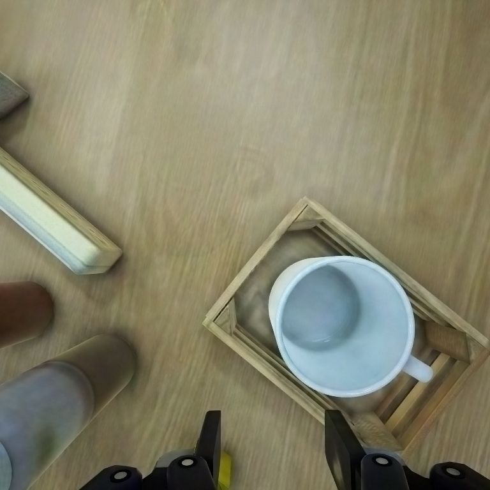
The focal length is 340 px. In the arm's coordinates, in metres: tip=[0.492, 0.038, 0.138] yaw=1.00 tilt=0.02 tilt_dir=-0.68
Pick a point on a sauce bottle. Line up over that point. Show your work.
Sauce bottle: pixel (37, 410)
Spot straight below the gripper: (259, 351)
Error right in the picture ≈ -0.109 m
Error up in the picture ≈ 0.006 m (as if seen from straight overhead; perspective puts the point's pixel below the landing spot)
Picture right, in the arm's axes = (cos(yaw), sin(yaw)) = (cos(1.00), sin(1.00)) = (0.540, 0.841)
Picture up, in the arm's axes = (-sin(yaw), cos(yaw)) = (-0.841, 0.540)
Move = error right * picture right + error up * picture up = -0.109 * (0.540, 0.841) + 0.006 * (-0.841, 0.540) = (-0.064, -0.088) m
New position = tip + move = (0.492, 0.038) + (-0.064, -0.088) = (0.428, -0.050) m
Length of the move = sqrt((-0.064)^2 + (-0.088)^2) = 0.109 m
Lined up to begin with (within 0.02 m)? 0.109 >= 0.02, so no
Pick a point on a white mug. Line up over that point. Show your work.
White mug: pixel (339, 308)
Spot straight below the gripper: (259, 351)
Error right in the picture ≈ 0.062 m
Error up in the picture ≈ 0.036 m
Picture right, in the arm's axes = (cos(yaw), sin(yaw)) = (cos(1.00), sin(1.00)) = (0.540, 0.841)
Picture up, in the arm's axes = (-sin(yaw), cos(yaw)) = (-0.841, 0.540)
Move = error right * picture right + error up * picture up = 0.062 * (0.540, 0.841) + 0.036 * (-0.841, 0.540) = (0.003, 0.072) m
New position = tip + move = (0.492, 0.038) + (0.003, 0.072) = (0.495, 0.110) m
Length of the move = sqrt(0.003^2 + 0.072^2) = 0.072 m
Lined up to begin with (within 0.02 m)? 0.072 >= 0.02, so no
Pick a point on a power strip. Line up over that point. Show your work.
Power strip: pixel (16, 185)
Spot straight below the gripper: (259, 351)
Error right in the picture ≈ -0.171 m
Error up in the picture ≈ 0.128 m
Picture right, in the arm's axes = (cos(yaw), sin(yaw)) = (cos(1.00), sin(1.00)) = (0.540, 0.841)
Picture up, in the arm's axes = (-sin(yaw), cos(yaw)) = (-0.841, 0.540)
Move = error right * picture right + error up * picture up = -0.171 * (0.540, 0.841) + 0.128 * (-0.841, 0.540) = (-0.200, -0.075) m
New position = tip + move = (0.492, 0.038) + (-0.200, -0.075) = (0.292, -0.037) m
Length of the move = sqrt((-0.200)^2 + (-0.075)^2) = 0.214 m
Lined up to begin with (within 0.02 m)? 0.214 >= 0.02, so no
